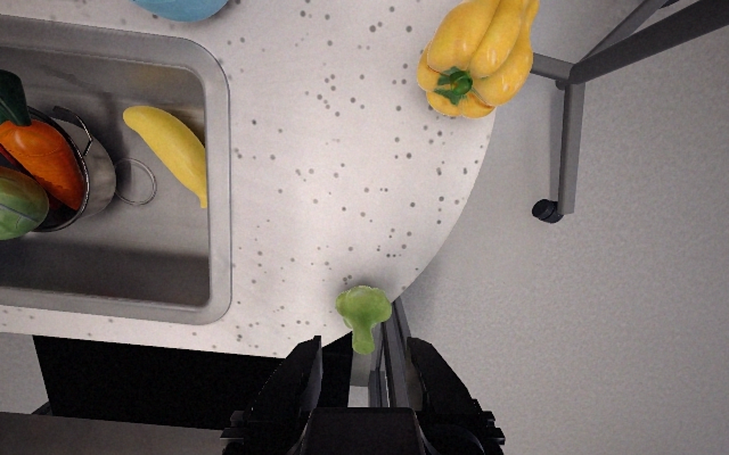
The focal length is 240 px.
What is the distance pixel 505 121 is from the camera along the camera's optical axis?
66.5 cm

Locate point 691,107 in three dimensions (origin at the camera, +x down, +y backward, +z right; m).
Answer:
(-0.329, -0.657, 0.895)

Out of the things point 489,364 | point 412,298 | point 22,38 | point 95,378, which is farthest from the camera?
point 489,364

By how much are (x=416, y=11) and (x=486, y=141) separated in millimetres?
86

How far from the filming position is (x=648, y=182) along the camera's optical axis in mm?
703

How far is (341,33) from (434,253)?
0.490 ft

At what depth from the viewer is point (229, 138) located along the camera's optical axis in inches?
6.00

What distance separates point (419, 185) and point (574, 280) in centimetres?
91.0

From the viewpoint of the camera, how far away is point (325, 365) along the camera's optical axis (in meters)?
0.352

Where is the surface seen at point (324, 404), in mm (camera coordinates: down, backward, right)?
(272, -368, -62)

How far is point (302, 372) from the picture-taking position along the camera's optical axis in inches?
4.04

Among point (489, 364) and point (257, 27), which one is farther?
point (489, 364)

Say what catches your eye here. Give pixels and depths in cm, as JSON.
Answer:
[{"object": "yellow bell pepper", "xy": [474, 41], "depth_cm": 9.8}, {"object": "green broccoli", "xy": [369, 303], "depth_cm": 15.3}, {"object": "yellow banana", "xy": [180, 155], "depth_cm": 18.8}]

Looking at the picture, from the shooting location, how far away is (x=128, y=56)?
0.461ft

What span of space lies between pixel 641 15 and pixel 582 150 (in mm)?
292

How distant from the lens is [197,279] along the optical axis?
209 millimetres

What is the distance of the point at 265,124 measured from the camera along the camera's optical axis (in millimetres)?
152

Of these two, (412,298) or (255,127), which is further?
(412,298)
